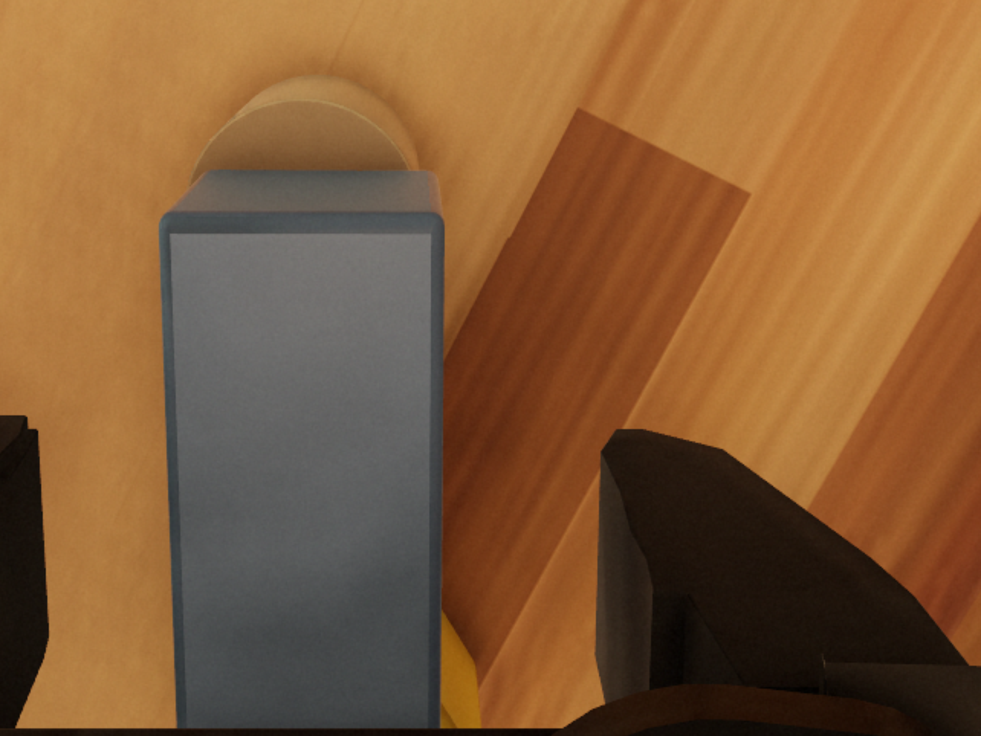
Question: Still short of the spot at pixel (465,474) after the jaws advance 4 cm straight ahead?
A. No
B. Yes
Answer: B. Yes

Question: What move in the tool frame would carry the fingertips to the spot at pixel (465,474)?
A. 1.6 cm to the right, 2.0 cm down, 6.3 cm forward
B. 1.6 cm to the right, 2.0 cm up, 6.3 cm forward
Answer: A. 1.6 cm to the right, 2.0 cm down, 6.3 cm forward

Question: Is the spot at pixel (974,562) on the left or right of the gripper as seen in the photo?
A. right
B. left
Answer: A. right

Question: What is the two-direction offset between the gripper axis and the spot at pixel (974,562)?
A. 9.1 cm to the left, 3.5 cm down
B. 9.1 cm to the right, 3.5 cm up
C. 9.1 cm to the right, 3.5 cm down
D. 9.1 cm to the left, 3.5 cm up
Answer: C. 9.1 cm to the right, 3.5 cm down

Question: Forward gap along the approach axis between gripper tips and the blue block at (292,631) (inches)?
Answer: 0.2 in.

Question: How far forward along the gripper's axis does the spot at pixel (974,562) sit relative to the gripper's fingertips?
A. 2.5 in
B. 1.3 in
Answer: A. 2.5 in

